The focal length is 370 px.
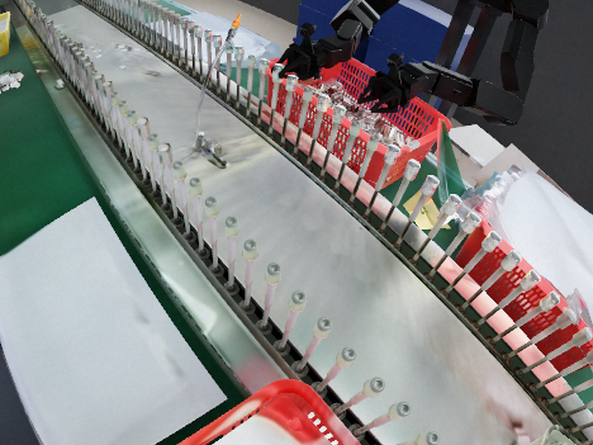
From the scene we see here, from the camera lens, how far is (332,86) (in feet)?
4.023

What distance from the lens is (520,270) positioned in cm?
72.7

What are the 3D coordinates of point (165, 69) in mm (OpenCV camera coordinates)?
(-457, -560, 1187)

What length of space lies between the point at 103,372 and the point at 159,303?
184 millimetres

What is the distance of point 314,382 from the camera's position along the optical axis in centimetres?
60.1

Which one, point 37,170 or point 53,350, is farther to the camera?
point 37,170

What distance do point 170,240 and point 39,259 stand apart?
1.109 ft

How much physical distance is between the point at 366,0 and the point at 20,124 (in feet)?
4.173

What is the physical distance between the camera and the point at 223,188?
84.6 centimetres

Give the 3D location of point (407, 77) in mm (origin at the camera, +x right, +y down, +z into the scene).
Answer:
(276, -360, 839)

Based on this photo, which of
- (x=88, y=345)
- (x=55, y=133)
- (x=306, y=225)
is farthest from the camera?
(x=55, y=133)

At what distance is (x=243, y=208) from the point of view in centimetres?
81.5

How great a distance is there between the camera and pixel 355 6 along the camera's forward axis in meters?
1.001

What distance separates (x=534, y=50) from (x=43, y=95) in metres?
1.706

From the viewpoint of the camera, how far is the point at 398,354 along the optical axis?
0.646m

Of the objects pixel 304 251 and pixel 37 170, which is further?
pixel 37 170

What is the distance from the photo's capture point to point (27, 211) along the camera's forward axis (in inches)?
31.52

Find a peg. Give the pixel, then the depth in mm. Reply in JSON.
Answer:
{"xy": [323, 322], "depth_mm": 461}
